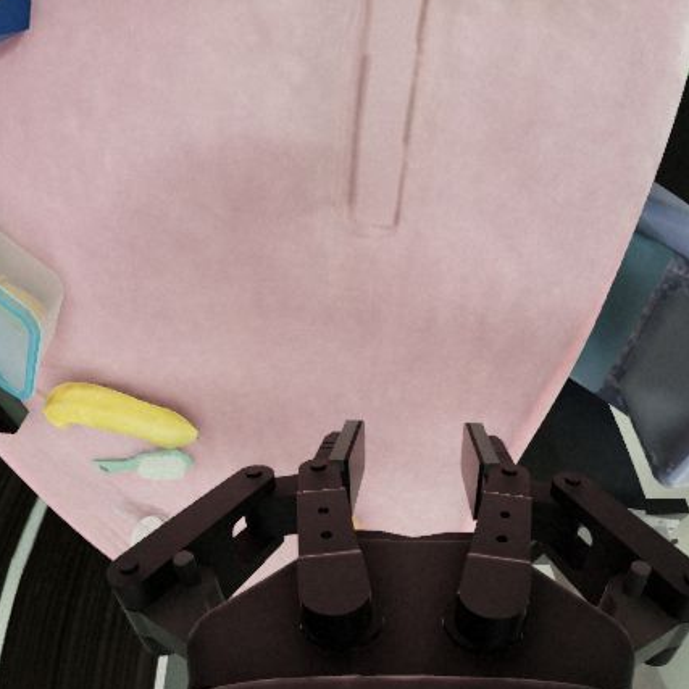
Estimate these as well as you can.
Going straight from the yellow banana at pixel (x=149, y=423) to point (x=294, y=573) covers 30.5cm.
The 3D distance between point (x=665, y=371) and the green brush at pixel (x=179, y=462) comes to 55.7cm.
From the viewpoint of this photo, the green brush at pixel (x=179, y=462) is 39.5cm away.
